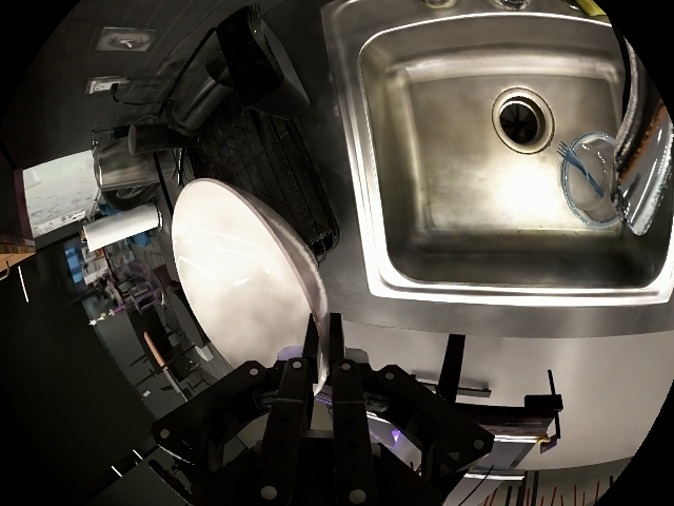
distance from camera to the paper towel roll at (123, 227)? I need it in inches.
23.8
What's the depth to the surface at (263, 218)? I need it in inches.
4.3
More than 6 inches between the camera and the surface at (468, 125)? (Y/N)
Y
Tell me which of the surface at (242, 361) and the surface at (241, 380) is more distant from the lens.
surface at (242, 361)
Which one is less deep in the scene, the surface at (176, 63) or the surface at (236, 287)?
surface at (236, 287)
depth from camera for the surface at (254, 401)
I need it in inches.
3.7
